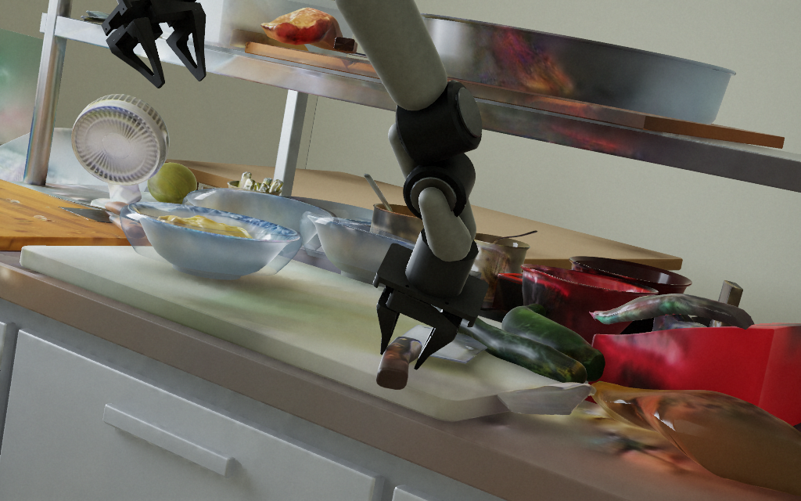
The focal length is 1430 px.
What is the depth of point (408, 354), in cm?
138.9
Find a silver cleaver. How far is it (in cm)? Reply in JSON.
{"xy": [401, 350], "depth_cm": 139.0}
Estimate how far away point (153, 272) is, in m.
1.688
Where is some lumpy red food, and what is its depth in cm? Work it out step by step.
Location: (325, 33)
Edge pixels: (271, 21), (341, 32)
Span in pixels = √((341 − 271)² + (32 − 21)²) = 71 px
True span ≈ 10.6 cm
Depth = focal length × true span / span in pixels = 1430 × 10.6 / 71 = 213.5 cm
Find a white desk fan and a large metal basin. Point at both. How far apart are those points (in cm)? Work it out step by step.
White desk fan: pixel (134, 151), depth ≈ 226.3 cm
Large metal basin: pixel (580, 67), depth ≈ 178.4 cm
Gap across the image ≈ 64.7 cm
Depth gap = 226.3 − 178.4 = 47.9 cm
Straight-line distance = √(gap across the image² + depth gap²) = √(64.7² + 47.9²) = 80.5 cm
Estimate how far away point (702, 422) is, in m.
1.318
